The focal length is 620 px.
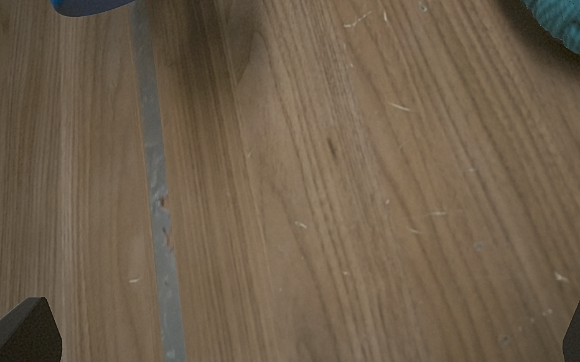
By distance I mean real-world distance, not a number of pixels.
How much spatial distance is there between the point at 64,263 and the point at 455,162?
302 mm

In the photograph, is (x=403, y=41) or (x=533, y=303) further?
(x=403, y=41)

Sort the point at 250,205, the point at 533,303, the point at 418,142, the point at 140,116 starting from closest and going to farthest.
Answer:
the point at 533,303 < the point at 418,142 < the point at 250,205 < the point at 140,116

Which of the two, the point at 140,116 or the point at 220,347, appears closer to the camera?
the point at 220,347

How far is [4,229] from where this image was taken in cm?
52.7

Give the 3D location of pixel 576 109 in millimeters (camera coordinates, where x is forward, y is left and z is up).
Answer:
(299, -138, 35)

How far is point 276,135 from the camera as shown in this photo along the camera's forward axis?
0.40 meters

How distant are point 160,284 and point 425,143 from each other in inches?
7.70

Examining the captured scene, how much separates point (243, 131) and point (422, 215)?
0.14 meters

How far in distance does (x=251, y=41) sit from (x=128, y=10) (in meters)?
0.15

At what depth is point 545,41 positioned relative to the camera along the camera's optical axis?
319 millimetres

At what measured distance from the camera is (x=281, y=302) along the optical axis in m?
0.36

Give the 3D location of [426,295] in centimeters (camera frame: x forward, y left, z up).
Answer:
(31.1, -6.8, -5.7)

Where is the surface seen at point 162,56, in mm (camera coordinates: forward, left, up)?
(487, 100, 97)

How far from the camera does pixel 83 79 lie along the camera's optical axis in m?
0.54

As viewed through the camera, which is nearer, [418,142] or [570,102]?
[570,102]

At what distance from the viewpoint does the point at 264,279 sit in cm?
36.7

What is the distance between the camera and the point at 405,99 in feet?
1.16

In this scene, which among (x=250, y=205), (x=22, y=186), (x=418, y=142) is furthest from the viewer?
(x=22, y=186)

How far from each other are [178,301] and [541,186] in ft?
0.75

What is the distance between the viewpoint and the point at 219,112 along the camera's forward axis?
1.418 feet

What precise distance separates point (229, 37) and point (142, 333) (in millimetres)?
213

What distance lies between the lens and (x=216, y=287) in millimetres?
385
